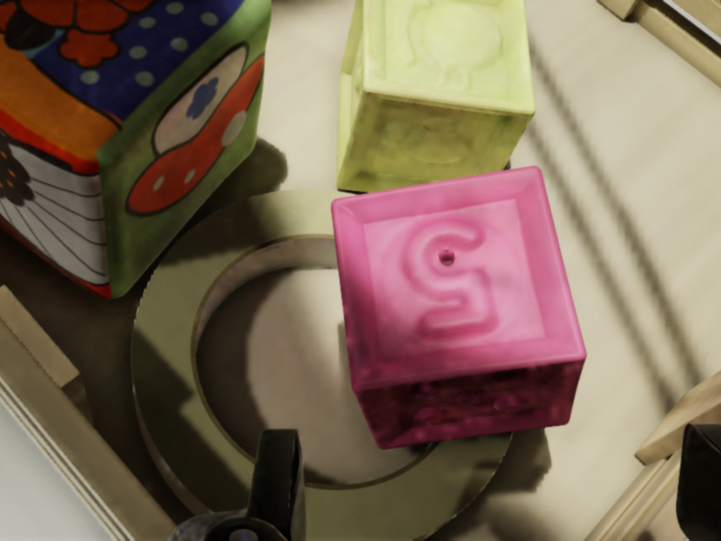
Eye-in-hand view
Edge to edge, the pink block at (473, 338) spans 2.1 inches.
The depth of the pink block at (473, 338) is 7.7 inches.
